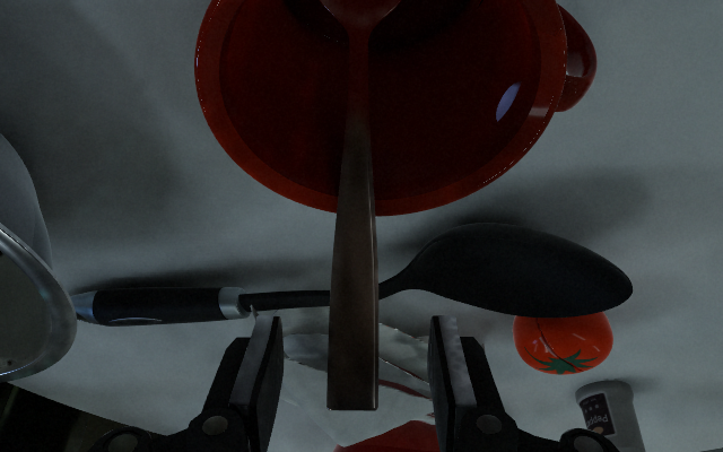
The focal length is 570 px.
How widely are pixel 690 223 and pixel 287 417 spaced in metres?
0.382

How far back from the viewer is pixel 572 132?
258 millimetres

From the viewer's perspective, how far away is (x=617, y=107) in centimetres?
24.7

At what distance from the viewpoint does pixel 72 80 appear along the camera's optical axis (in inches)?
9.35

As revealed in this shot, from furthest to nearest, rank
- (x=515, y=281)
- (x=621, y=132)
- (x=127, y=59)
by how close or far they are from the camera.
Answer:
(x=515, y=281)
(x=621, y=132)
(x=127, y=59)

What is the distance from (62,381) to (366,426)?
0.893 feet

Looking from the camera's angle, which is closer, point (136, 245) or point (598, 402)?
point (136, 245)

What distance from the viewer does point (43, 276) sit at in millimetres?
214

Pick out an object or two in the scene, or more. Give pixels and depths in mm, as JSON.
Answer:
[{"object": "black serving spoon", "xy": [459, 253], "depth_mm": 324}, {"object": "metal spoon", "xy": [356, 217], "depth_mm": 172}]

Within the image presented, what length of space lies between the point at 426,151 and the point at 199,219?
0.552 ft

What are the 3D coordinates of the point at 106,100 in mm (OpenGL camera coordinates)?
(-110, 55, -245)

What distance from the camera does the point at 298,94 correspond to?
7.48 inches

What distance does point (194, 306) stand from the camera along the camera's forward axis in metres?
0.331

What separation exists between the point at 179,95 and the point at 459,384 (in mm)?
176

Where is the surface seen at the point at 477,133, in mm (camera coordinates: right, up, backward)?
(35, 28, -170)

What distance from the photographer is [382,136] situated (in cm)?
19.1

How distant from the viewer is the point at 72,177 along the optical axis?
0.283m
